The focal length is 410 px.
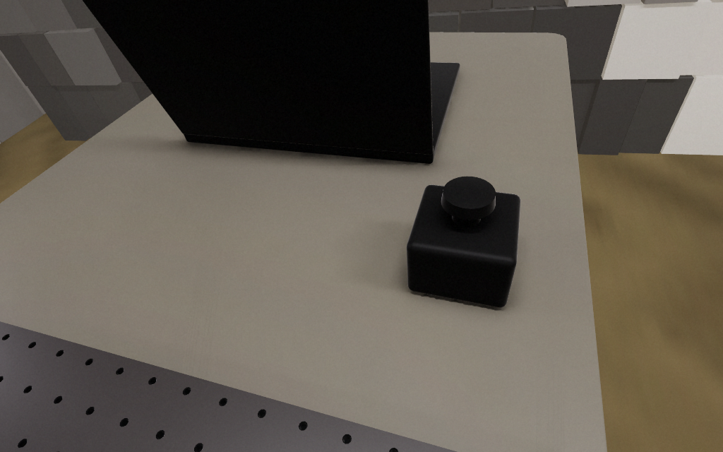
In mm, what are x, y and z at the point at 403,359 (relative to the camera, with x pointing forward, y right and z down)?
(302, 31, 99)

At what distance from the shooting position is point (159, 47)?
42.6cm

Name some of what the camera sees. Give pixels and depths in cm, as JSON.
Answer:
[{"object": "push button box", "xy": [453, 234], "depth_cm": 30.8}]

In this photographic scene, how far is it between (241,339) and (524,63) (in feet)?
1.921

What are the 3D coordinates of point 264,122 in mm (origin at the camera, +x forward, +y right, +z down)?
(487, -116, -123)

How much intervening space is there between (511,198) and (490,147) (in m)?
0.173

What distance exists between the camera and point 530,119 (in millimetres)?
522

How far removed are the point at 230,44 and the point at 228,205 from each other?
0.165 m

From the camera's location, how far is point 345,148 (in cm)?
49.0

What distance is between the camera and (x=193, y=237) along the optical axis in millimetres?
422

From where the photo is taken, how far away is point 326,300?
34.8 cm

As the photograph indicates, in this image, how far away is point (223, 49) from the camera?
40.5cm

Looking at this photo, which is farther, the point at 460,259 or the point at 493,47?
the point at 493,47

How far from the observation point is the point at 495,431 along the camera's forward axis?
26.0 cm

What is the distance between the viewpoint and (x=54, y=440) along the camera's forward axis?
0.272m

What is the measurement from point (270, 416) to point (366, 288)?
12.7 cm

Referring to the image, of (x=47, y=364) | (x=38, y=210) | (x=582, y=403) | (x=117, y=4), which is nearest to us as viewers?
(x=582, y=403)
